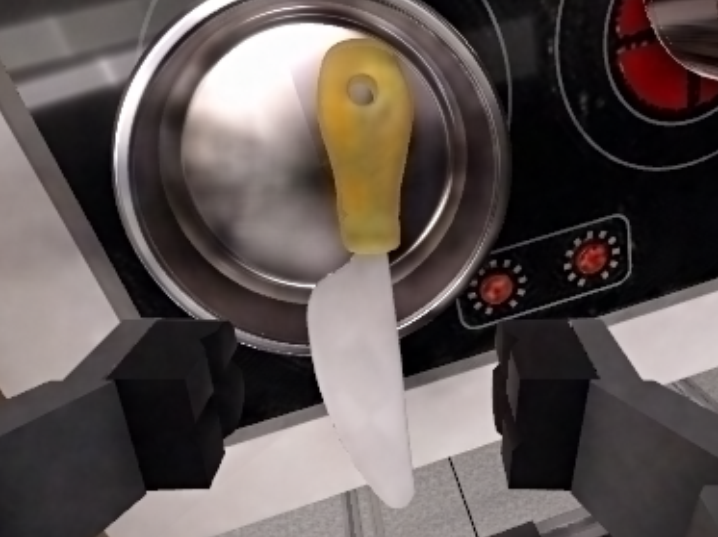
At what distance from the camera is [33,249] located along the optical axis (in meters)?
0.17

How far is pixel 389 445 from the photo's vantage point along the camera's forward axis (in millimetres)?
156

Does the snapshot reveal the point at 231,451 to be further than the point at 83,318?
Yes

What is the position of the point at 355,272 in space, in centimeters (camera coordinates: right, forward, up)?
(0.0, 14.9, -0.1)

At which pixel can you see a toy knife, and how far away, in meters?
[335,316], 0.150 meters

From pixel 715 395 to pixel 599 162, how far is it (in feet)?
4.27

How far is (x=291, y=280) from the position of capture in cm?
17.4

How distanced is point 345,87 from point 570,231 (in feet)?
0.31

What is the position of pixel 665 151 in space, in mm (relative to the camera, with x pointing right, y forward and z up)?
(105, 171, 40)

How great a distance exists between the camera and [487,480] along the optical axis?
118.3 cm

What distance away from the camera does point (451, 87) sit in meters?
0.15

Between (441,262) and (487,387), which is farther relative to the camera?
(487,387)

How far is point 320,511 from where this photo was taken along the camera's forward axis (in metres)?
1.15

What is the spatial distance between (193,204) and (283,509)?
133mm

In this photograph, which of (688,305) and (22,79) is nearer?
(22,79)

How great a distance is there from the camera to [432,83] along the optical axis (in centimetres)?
15.3

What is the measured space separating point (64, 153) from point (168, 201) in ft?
0.10

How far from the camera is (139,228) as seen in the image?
134 mm
